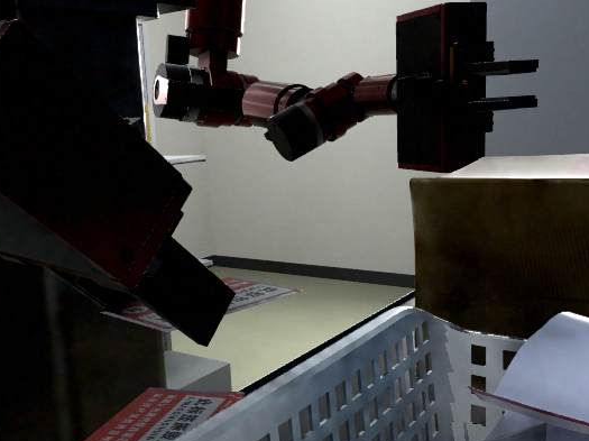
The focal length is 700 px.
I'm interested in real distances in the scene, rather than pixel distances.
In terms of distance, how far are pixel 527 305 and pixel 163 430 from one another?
0.694 ft

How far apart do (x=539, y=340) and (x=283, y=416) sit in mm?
146

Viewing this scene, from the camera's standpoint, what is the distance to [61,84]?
0.21m

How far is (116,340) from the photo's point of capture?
70.7 centimetres

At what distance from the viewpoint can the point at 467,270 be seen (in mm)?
412

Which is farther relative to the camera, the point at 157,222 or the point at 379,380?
the point at 379,380

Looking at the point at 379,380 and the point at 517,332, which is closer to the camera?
the point at 379,380

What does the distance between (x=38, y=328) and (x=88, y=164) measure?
19.56 inches

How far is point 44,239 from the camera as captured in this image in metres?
0.23

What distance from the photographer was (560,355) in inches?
11.96

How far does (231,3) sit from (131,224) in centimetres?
83.9

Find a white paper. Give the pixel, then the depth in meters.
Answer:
(572,355), 0.302 meters

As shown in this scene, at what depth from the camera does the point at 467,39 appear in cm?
65.1

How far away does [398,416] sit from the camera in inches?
15.65

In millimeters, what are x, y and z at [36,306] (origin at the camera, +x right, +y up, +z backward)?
(-249, -83, -659)

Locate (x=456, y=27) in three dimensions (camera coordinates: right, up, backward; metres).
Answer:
(0.141, 0.170, -0.645)

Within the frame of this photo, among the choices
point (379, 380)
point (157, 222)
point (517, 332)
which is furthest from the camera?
point (517, 332)

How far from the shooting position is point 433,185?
411mm
